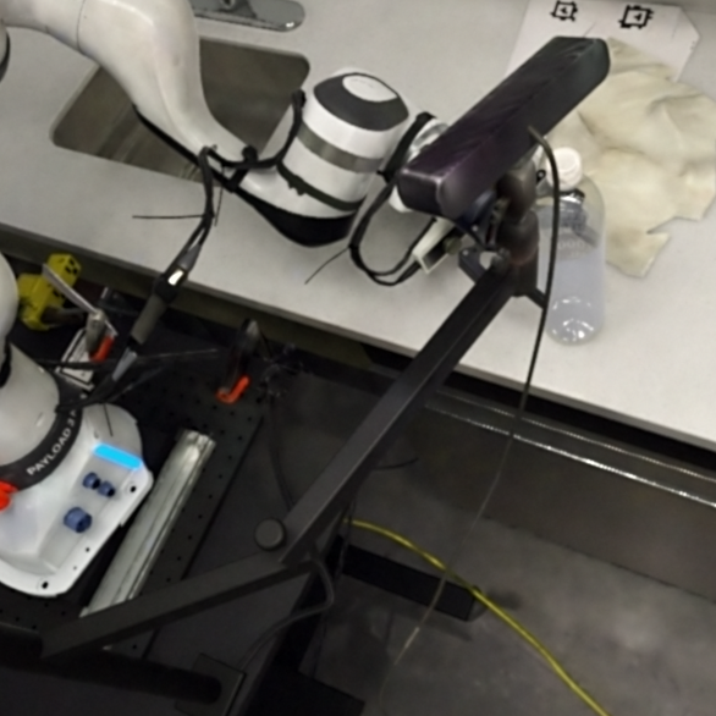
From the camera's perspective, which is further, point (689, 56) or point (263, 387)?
point (689, 56)

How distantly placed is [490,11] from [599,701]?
4.103ft

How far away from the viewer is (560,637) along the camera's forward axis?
5.282 ft

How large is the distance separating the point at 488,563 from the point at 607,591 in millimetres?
252

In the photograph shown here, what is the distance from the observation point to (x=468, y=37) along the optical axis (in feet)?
3.992

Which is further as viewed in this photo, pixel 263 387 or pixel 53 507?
pixel 263 387

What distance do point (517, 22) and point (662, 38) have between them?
0.699 feet

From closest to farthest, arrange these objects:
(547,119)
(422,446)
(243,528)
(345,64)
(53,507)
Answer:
1. (547,119)
2. (53,507)
3. (243,528)
4. (345,64)
5. (422,446)

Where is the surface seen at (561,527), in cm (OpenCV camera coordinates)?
(37.9, 31.6, 149.6)

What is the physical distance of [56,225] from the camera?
49.39 inches

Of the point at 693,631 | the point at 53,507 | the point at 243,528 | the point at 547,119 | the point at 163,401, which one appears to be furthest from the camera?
the point at 693,631

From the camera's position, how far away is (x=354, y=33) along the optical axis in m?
1.281

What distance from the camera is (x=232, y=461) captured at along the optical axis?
38.18 inches

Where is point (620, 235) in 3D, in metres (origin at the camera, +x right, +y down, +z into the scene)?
(0.322, -0.150, 0.986)

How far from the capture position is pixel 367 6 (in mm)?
1302

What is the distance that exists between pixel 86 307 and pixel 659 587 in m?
1.203

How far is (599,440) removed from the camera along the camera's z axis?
1.043 m

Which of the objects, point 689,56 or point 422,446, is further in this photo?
point 422,446

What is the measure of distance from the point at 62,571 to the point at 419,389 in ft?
1.754

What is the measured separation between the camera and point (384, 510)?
1832 mm

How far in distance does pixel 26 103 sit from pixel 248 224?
510 millimetres

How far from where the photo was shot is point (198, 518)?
0.948m

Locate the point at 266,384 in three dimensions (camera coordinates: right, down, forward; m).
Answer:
(-0.107, 0.032, 0.994)
